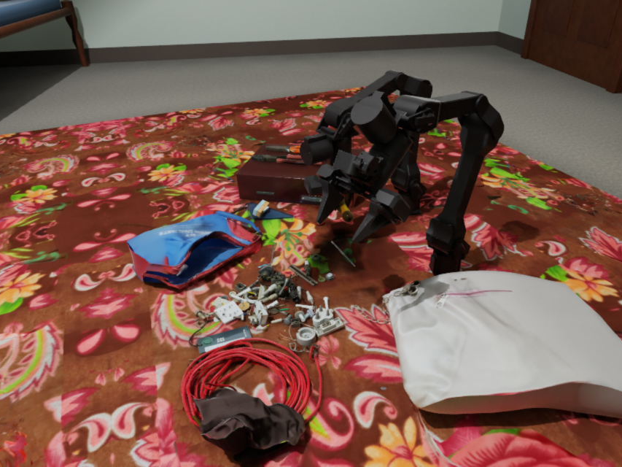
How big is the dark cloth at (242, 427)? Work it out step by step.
True size: about 15.6 cm
Endpoints: (201, 416), (296, 443)
Apparent size = sqrt((296 - 201)^2 + (443 - 416)^2) = 99 px
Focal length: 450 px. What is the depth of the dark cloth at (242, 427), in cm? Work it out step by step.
Depth = focal length * true size / apparent size = 450 * 15.6 / 99 = 70.9 cm
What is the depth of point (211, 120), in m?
2.194
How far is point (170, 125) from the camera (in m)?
2.137
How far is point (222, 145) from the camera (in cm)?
190.1
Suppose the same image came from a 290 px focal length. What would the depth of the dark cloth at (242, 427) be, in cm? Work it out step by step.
Depth = focal length * true size / apparent size = 290 * 15.6 / 99 = 45.7 cm
